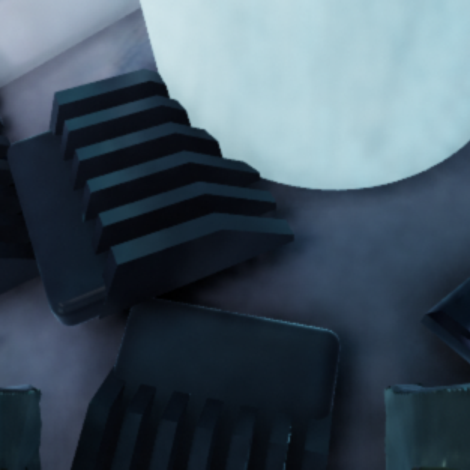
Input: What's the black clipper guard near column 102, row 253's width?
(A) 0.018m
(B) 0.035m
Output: (B) 0.035m
